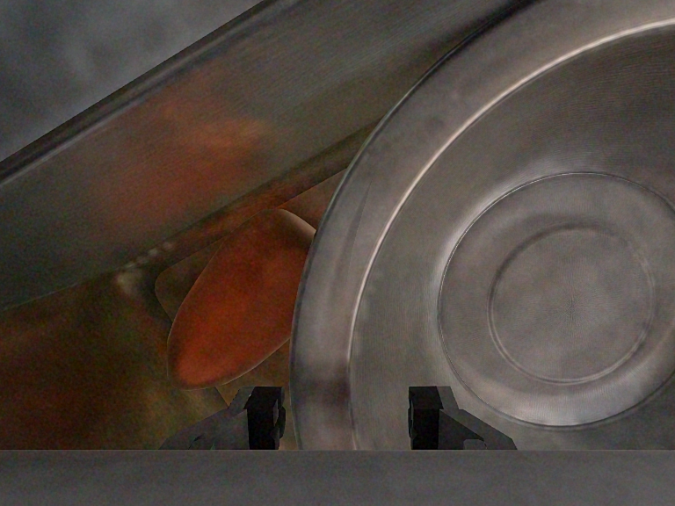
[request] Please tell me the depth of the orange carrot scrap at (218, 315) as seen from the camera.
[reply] 21.2 centimeters
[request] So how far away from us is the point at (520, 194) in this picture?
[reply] 23.9 centimeters
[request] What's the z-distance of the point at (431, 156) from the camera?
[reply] 14.4 centimeters
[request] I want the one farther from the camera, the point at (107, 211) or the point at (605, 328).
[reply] The point at (605, 328)
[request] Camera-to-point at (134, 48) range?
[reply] 6.7 centimeters
